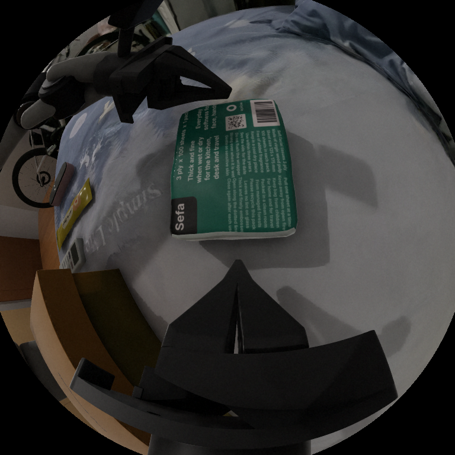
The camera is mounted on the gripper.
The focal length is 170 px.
range to the yellow snack packet (millimeters):
207
the green white package at (223, 179) ahead of fingertips along the tool axis (millimeters):
30
fingertips to the white remote control (millimeters):
273
the black pink rounded block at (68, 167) offset from the gripper tips along pointing direction (millimeters):
157
point (239, 172) observed depth (millimeters):
116
TCP correction for the green white package at (223, 179) (millimeters; use signs: + is left and down):
[13, -54]
